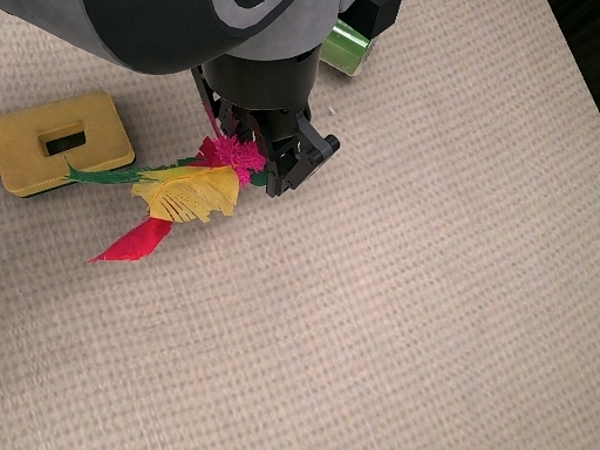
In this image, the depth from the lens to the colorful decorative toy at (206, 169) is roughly 35 centimetres.
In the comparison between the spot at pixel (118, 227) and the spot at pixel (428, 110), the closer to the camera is the spot at pixel (118, 227).
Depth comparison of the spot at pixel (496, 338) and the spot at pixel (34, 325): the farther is the spot at pixel (496, 338).
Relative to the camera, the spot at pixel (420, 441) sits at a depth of 46 centimetres.
